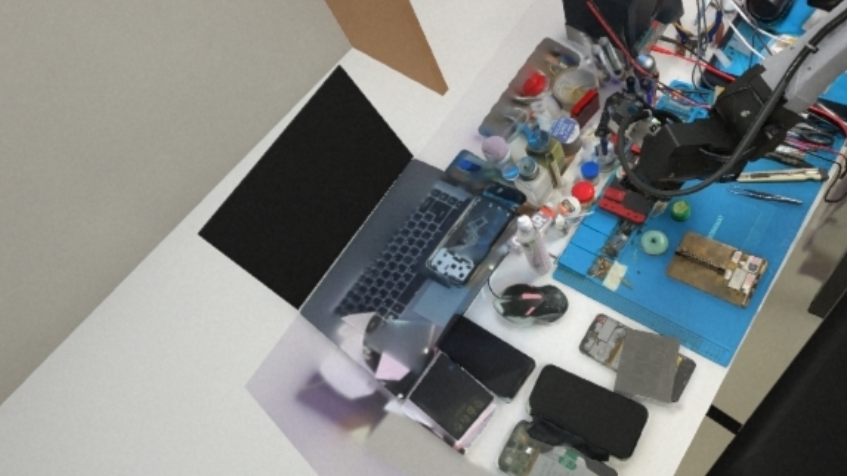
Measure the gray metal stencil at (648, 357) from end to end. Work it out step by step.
Real size ≈ 9.7 cm
Edges: (641, 397), (654, 332)
Size in pixels = sqrt((654 - 641)^2 + (397 - 332)^2) = 66 px
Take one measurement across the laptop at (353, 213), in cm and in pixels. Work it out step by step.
Real size ≈ 42.4 cm
Edges: (270, 145), (468, 307)
Size in pixels = sqrt((468 - 270)^2 + (307 - 145)^2) = 256 px
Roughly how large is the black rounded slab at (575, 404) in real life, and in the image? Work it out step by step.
Real size ≈ 16.1 cm
Edges: (533, 384), (639, 436)
Size in pixels = sqrt((639 - 533)^2 + (436 - 384)^2) = 118 px
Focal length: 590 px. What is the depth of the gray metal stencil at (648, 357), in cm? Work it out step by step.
Distance = focal length * real size / size in pixels = 590 * 9.7 / 66 = 86.7 cm
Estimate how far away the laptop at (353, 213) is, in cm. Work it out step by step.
Distance = focal length * real size / size in pixels = 590 * 42.4 / 256 = 97.7 cm
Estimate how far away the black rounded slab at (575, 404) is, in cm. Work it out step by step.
Distance = focal length * real size / size in pixels = 590 * 16.1 / 118 = 80.5 cm
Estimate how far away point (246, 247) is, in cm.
98.2
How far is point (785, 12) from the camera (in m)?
1.05
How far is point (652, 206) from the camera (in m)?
0.96
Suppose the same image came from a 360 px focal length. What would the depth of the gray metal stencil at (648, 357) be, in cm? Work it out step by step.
Distance = focal length * real size / size in pixels = 360 * 9.7 / 66 = 52.9 cm
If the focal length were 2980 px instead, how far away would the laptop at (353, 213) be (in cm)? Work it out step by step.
Distance = focal length * real size / size in pixels = 2980 * 42.4 / 256 = 493.6 cm
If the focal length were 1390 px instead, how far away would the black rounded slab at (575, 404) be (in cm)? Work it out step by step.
Distance = focal length * real size / size in pixels = 1390 * 16.1 / 118 = 189.7 cm
